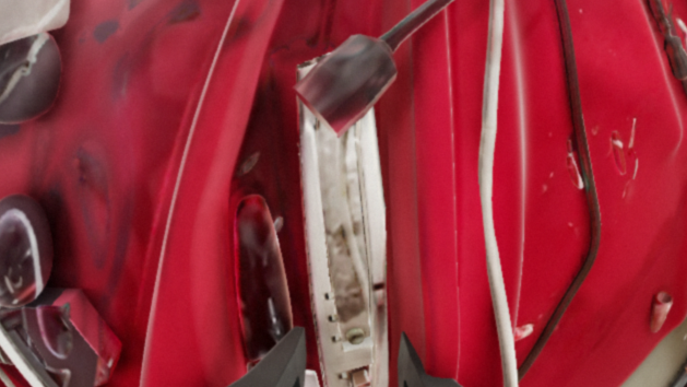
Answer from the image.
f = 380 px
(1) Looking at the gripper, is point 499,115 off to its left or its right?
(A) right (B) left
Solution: (A)
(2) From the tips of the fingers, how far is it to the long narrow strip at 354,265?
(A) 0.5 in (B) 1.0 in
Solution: (B)
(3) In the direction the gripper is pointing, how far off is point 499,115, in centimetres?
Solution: 0.6 cm
